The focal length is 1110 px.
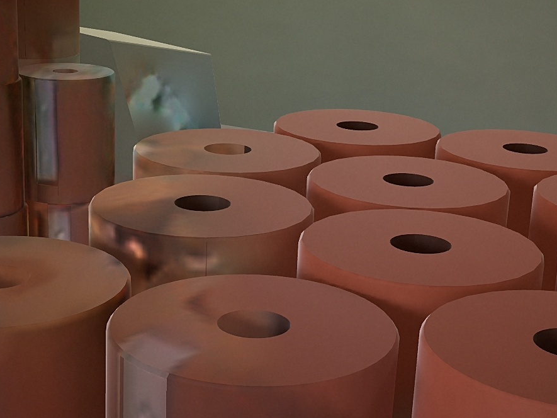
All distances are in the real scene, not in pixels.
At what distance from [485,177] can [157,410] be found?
0.210m

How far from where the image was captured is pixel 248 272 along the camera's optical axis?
0.363 meters

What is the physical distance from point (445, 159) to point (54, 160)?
46.1cm

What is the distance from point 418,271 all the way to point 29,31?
0.665 m

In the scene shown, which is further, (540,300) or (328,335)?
(540,300)

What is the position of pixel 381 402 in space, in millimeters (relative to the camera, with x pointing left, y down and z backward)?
(-26, 50, -286)

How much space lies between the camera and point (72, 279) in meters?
0.334

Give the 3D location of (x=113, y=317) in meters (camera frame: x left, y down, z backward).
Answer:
(0.045, 0.029, -0.301)

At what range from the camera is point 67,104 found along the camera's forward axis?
0.858 m

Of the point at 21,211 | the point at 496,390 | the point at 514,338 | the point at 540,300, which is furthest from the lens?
the point at 21,211

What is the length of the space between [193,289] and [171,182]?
0.323 feet

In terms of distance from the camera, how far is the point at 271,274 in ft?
1.207

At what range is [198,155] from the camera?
458mm

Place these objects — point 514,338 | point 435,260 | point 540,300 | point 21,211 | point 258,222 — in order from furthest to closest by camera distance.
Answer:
point 21,211 > point 258,222 > point 435,260 > point 540,300 > point 514,338

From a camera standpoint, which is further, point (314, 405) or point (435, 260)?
point (435, 260)

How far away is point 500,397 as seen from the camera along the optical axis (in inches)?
10.23

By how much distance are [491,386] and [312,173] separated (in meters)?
0.187

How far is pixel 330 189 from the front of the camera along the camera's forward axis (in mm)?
417

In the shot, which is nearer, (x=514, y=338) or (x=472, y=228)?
(x=514, y=338)

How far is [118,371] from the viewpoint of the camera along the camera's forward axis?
28.3cm

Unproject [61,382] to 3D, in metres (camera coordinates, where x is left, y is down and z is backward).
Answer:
(0.060, 0.048, -0.309)

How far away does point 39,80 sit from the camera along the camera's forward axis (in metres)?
0.856

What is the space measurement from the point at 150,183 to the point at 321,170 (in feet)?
0.234
